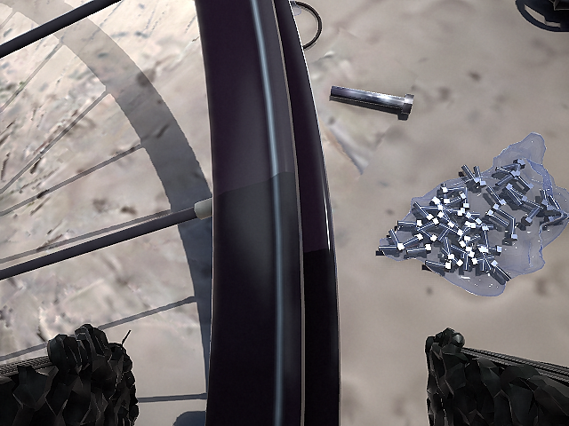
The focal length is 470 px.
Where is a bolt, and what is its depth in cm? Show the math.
Pixel: (405, 101)
Edge pixels: (331, 88), (412, 104)
Size in pixels = √((412 − 331)² + (104 − 88)²) = 83 px
True size ≈ 4.6 cm
Distance from the camera = focal length × true size / size in pixels = 470 × 4.6 / 83 = 26.0 cm
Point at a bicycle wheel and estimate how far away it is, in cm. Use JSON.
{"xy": [260, 274], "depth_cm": 6.1}
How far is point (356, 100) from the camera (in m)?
0.267
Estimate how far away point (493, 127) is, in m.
0.260
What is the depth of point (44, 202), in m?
0.256
